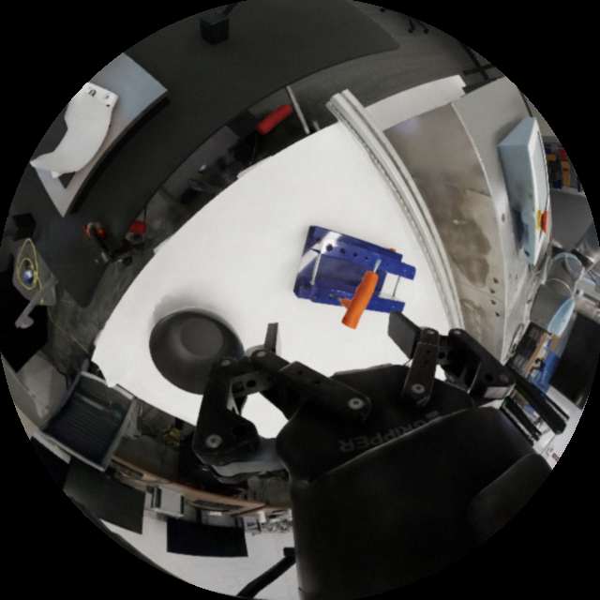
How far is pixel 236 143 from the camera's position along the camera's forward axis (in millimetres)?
735

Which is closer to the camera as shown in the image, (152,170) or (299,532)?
(299,532)

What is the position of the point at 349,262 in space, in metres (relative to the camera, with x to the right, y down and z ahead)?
(0.092, -0.070, 0.383)

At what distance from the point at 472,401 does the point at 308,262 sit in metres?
0.328

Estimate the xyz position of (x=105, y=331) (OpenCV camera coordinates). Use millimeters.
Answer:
(-350, 56, 259)

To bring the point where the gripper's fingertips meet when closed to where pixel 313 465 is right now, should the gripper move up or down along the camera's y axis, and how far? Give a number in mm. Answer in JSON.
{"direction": "down", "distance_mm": 32}

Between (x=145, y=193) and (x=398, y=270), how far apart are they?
1.497 ft

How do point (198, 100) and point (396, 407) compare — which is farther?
point (198, 100)

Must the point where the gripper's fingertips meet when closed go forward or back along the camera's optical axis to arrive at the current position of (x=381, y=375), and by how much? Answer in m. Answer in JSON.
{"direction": "back", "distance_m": 0.081}

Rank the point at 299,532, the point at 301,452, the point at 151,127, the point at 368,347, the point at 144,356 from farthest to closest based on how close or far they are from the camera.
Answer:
the point at 368,347 > the point at 144,356 > the point at 151,127 > the point at 301,452 > the point at 299,532

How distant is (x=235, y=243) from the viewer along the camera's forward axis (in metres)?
0.321

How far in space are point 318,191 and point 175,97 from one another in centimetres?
33.5

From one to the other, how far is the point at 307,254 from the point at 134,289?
30.8 cm

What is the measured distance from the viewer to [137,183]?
9.73 inches

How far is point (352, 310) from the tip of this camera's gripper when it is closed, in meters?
0.086

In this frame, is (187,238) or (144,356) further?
(144,356)

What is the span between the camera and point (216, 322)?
357 millimetres

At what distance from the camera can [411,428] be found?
2.18 inches

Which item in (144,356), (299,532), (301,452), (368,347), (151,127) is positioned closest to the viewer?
(299,532)

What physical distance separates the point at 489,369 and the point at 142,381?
0.510 metres

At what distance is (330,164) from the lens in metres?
0.309

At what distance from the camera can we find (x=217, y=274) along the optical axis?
1.089 ft

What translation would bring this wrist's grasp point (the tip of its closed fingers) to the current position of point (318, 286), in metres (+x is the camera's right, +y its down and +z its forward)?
(-0.001, -0.036, 0.131)

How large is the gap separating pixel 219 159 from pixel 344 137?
714 mm

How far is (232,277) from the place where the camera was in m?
0.340

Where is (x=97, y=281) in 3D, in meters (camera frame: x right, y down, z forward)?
(-0.405, -0.037, 0.280)

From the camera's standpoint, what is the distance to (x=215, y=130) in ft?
0.833
